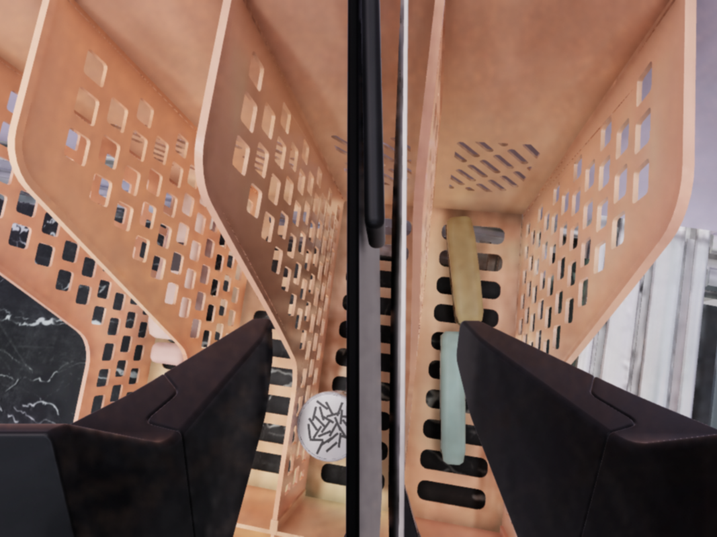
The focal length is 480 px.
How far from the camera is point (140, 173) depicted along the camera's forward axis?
0.27 m

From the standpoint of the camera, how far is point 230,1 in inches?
7.26

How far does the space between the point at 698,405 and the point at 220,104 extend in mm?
470

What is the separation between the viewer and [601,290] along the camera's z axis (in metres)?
0.22

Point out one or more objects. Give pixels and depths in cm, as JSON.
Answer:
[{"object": "flat black-grey slab", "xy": [367, 68], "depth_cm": 12.5}, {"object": "beige stapler", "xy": [460, 288], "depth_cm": 39.5}]

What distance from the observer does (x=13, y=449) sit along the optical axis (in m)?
0.04

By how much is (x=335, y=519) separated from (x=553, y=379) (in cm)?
33.3

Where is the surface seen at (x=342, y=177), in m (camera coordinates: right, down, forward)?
(-0.013, -0.073, 0.388)

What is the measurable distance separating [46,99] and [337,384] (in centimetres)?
30.4

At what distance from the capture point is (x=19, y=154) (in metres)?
0.19

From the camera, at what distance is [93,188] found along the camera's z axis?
0.34m

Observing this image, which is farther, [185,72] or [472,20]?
[185,72]

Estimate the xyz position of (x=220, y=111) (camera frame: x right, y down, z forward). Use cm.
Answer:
(-5.4, -6.1, 18.6)

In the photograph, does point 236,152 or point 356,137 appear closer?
point 356,137

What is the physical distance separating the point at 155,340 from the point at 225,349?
39.9cm

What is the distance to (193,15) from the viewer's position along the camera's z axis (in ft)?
0.69

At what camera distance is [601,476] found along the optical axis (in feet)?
0.21

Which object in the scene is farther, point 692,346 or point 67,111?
point 692,346
